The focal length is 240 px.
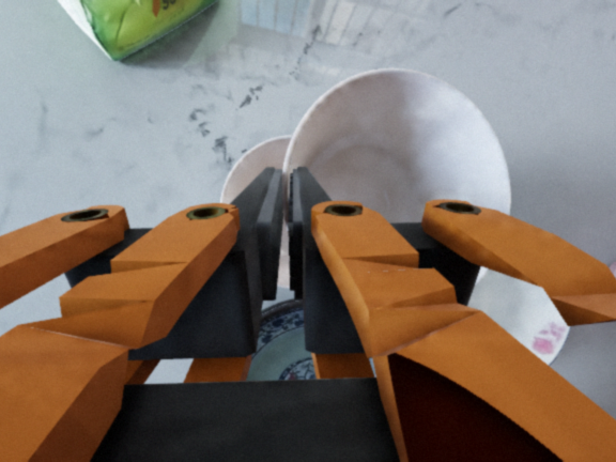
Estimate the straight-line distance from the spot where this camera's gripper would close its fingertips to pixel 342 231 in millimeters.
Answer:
80

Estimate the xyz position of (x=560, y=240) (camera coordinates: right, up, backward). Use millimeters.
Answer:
(30, -1, -31)

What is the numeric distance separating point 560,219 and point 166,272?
438 mm

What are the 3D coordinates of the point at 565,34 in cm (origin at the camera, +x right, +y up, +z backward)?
(31.4, 24.2, -31.7)

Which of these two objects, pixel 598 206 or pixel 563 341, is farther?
pixel 598 206

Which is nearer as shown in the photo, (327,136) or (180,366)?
(327,136)

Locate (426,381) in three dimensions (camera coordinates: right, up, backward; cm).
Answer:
(0.8, -1.1, -1.8)

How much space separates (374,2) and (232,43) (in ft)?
0.519

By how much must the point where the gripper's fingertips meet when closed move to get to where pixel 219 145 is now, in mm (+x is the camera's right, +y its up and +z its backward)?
(-75, 63, -120)

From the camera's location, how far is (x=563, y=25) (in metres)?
0.316

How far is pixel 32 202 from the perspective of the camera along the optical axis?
0.639 feet

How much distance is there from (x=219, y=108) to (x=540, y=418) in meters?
0.267

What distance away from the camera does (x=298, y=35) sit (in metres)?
0.244

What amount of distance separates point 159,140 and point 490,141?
246 mm

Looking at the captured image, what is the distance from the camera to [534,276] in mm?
26

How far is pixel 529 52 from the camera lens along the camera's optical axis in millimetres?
306

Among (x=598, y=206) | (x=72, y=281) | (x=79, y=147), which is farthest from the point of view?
(x=598, y=206)

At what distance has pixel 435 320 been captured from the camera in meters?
0.019

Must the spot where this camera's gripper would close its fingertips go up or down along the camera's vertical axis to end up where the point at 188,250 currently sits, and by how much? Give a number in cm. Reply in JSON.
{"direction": "down", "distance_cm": 1.9}

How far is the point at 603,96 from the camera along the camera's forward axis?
33.2cm

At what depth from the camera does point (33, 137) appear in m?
0.195

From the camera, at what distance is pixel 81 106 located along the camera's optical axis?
0.665 ft

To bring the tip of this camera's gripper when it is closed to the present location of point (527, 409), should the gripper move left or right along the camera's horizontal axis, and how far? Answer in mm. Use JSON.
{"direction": "right", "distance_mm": 21}

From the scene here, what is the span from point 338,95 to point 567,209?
37.2cm

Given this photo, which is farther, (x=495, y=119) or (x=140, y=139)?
(x=495, y=119)

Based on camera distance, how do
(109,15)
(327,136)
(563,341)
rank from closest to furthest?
(327,136) < (109,15) < (563,341)

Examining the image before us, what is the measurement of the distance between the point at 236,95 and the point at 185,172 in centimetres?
8.9
